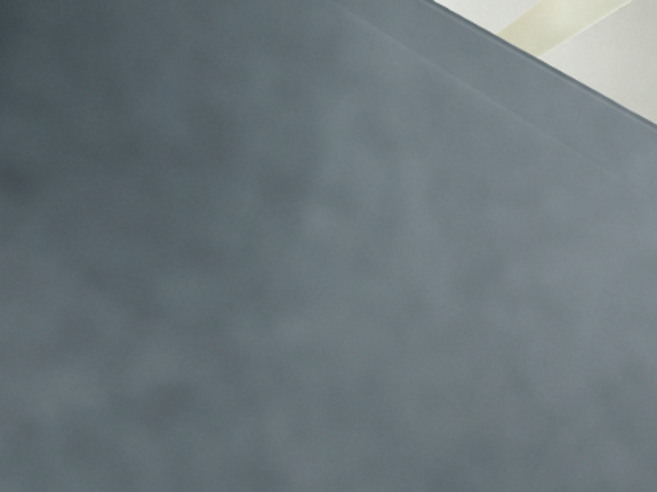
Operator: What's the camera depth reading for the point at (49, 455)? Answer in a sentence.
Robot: The depth is 21.8 centimetres.
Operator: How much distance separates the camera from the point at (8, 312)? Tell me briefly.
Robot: Looks like 21.6 centimetres.
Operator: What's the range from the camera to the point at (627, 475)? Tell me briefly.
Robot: 27.4 centimetres or so.
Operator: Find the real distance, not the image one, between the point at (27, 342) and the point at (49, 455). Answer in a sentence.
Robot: It comes to 1.9 centimetres.
